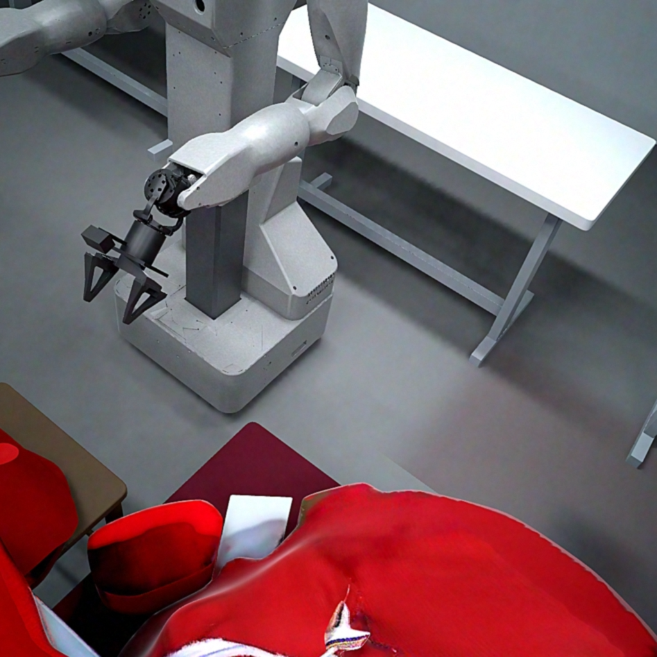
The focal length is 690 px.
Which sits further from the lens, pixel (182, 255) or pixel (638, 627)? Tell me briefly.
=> The more distant is pixel (182, 255).
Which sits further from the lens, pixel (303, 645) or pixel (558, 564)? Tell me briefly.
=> The more distant is pixel (558, 564).
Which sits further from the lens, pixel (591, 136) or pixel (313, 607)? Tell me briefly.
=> The more distant is pixel (591, 136).
